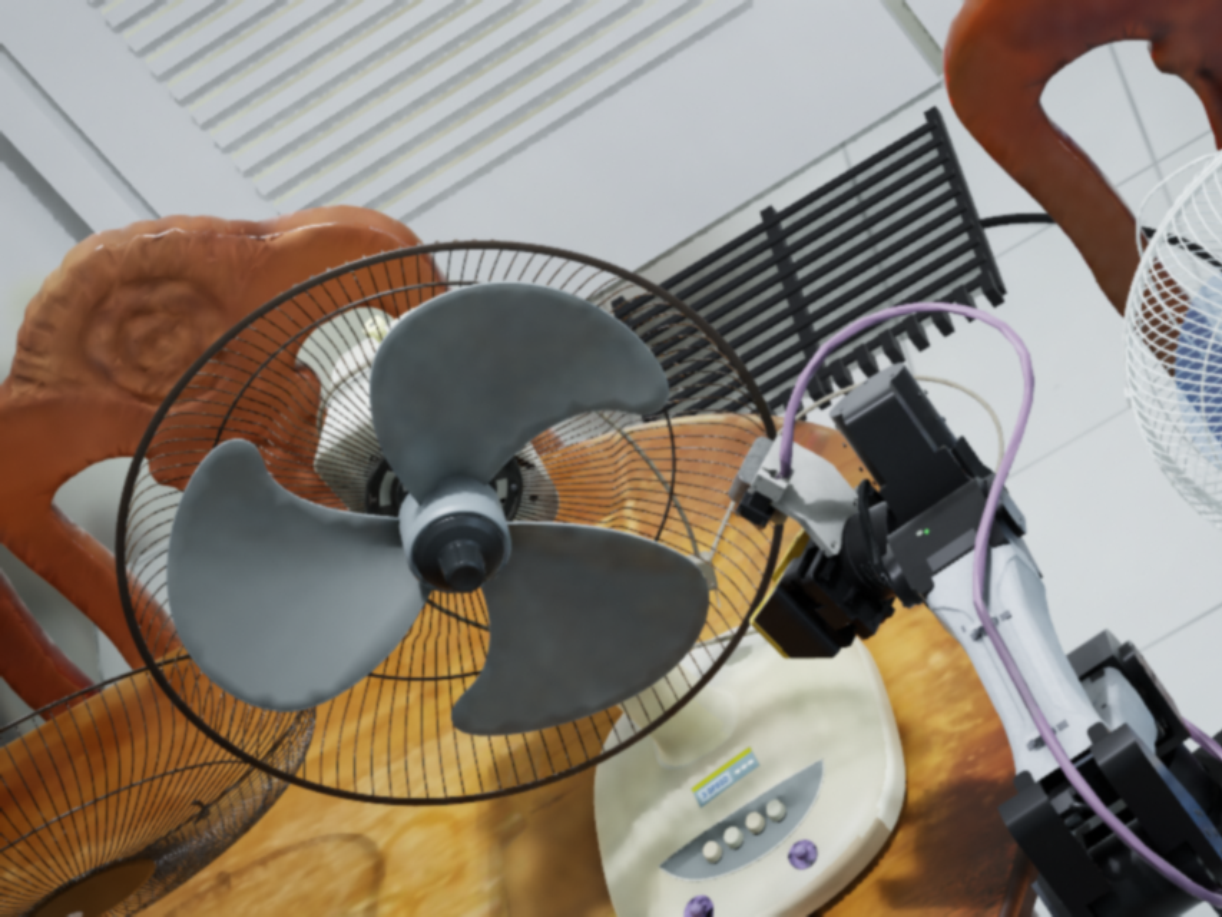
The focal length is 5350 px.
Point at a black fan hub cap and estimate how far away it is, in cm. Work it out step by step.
Location: (454, 553)
Endpoints: (428, 582), (489, 521)
Size in pixels = √((489 - 428)² + (582 - 521)²) = 86 px
True size ≈ 5.8 cm
Depth = focal length × true size / size in pixels = 5350 × 5.8 / 86 = 360.8 cm
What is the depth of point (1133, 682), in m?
3.332
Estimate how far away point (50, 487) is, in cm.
408.7
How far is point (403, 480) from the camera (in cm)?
339.5
